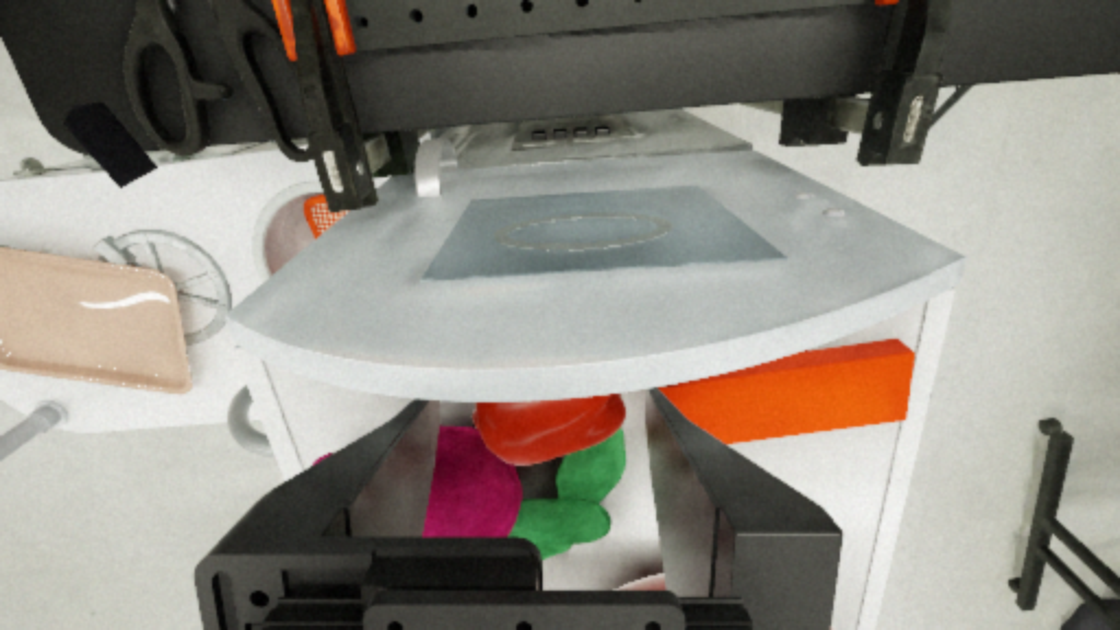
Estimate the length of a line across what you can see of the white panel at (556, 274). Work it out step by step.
Real span: about 23.8 cm
Edges: (286, 263), (943, 290)
Span in pixels = sqrt((943 - 286)^2 + (290 - 263)^2) = 658 px
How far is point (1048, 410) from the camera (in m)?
1.227
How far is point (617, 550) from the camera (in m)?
0.246
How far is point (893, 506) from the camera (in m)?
0.237
